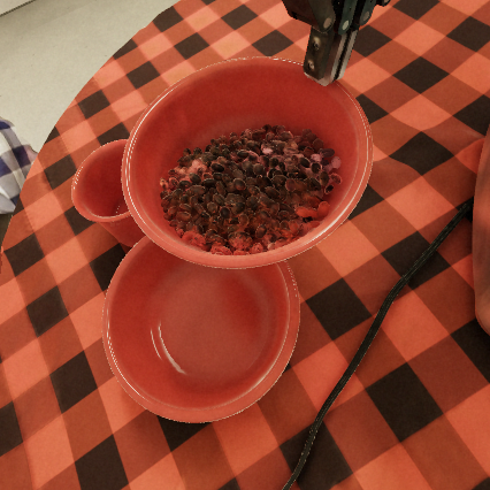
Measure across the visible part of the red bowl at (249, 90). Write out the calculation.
Physical size ≈ 16.0 cm
Edge pixels: (123, 193), (371, 131)
Apparent size = √((371 − 123)² + (193 − 131)²) = 256 px
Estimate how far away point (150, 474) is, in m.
0.32
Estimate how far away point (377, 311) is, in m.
0.34
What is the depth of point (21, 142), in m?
0.86
